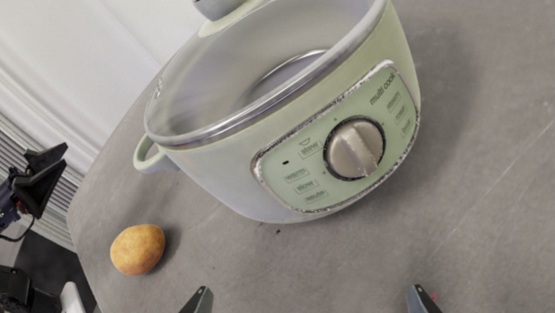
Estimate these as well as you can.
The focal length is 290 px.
Prompt: Which way must you shift to be aligned with the brown potato at <141, 254>: left or right? Tell me briefly.
Response: Left for the brown potato at <141, 254>.

Prompt: fingertips—the point at <520, 135> distance? A rough figure will do. Tell me briefly.
Response: The gap is 0.23 meters.

Prompt: By how much, and which way, is the clear lid at <218, 75> off to the side of the gripper? A rough figure will do. Tell me briefly.
Response: 0.06 meters left, roughly.

Prompt: Euclidean distance, fingertips → the point at <320, 196>? A rough figure will do. Tell me briefly.
Response: Looks like 0.08 meters.

